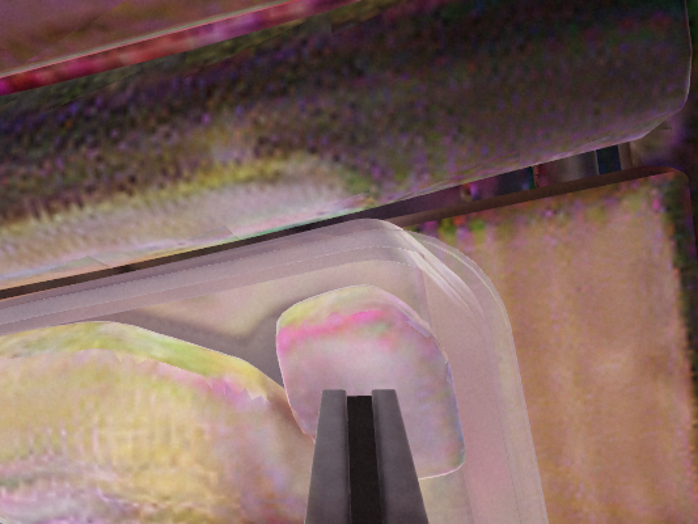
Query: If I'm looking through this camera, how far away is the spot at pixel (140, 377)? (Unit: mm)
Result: 175 millimeters
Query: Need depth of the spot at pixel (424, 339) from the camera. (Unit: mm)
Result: 171 millimeters
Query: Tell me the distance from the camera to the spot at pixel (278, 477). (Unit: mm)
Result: 178 millimeters
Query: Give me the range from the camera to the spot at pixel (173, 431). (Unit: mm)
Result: 175 millimeters
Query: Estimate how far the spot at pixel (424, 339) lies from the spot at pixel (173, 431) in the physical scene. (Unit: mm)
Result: 61 millimeters
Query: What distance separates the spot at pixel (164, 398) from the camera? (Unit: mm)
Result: 175 millimeters
